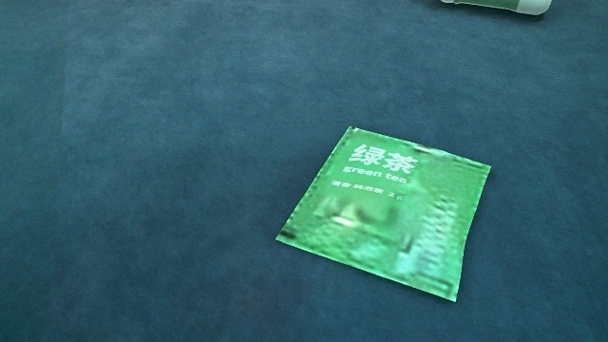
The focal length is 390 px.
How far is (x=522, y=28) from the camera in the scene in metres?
0.345

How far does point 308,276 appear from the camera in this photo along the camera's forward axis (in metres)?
0.183

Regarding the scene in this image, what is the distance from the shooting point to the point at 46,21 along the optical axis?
40.7cm

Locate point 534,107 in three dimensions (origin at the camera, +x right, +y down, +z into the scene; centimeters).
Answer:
(15.5, -4.2, 26.5)

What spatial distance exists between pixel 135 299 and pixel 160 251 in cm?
2.6

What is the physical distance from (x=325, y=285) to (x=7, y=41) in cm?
39.5

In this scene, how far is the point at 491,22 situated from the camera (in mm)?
357

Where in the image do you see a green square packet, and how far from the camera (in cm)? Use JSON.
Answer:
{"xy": [352, 197], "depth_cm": 20.8}

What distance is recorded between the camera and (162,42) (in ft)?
1.182

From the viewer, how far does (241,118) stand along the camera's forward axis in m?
0.273

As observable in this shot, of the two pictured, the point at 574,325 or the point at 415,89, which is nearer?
the point at 574,325

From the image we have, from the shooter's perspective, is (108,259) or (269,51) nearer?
(108,259)

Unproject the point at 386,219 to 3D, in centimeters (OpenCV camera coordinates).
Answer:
(4.1, 2.4, 19.6)

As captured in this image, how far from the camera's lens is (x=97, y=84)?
0.314 m

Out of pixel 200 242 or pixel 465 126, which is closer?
pixel 200 242

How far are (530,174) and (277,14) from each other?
0.276 meters

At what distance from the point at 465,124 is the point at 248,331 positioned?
0.603 ft

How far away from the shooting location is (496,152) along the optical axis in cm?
23.6
